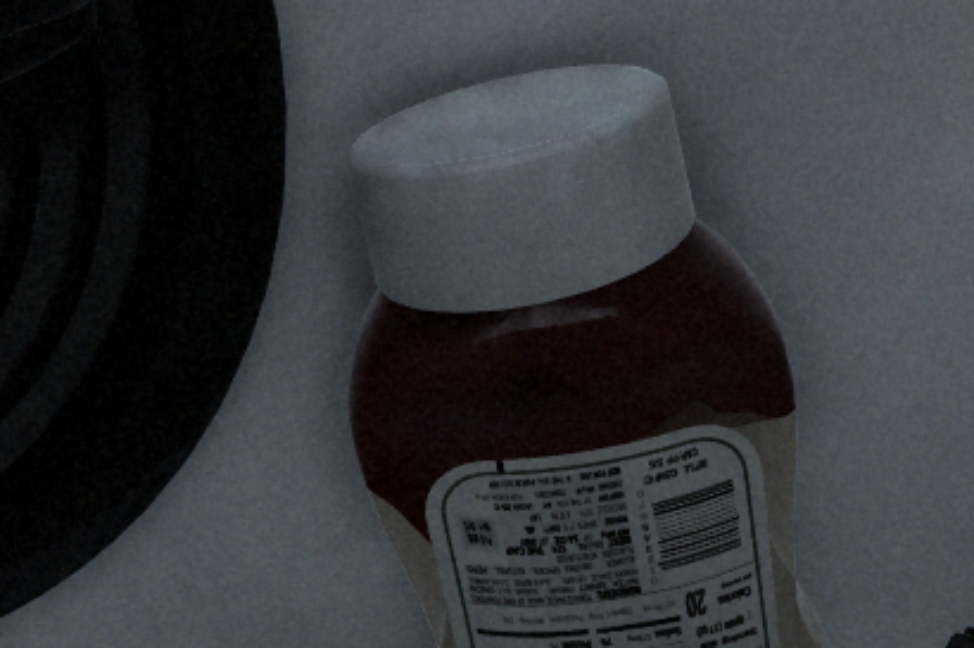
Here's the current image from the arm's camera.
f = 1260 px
The gap from the gripper tips to the spot at pixel (538, 447) is around 8 centimeters.
The forward offset of the spot at pixel (918, 364) from the gripper's fingertips along the gripper's axis is 12 centimeters.
The sideways correction needed to align the end effector with the spot at pixel (918, 364) is 10 centimeters right.
